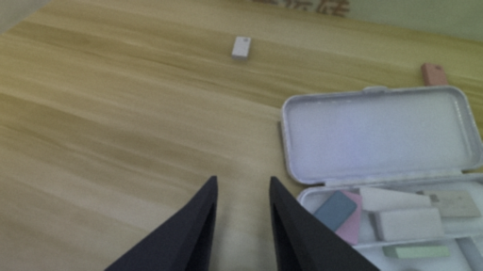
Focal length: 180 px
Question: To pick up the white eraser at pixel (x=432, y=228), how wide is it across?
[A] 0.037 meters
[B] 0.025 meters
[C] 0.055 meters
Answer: [B] 0.025 meters

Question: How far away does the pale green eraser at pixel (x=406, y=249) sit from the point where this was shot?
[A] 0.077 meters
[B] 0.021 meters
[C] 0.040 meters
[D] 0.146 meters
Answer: [D] 0.146 meters

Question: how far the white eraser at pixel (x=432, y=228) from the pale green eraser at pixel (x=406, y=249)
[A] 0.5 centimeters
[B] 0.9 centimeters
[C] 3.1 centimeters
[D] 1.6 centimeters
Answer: [C] 3.1 centimeters

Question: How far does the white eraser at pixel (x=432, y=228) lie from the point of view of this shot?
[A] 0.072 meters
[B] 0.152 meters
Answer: [B] 0.152 meters

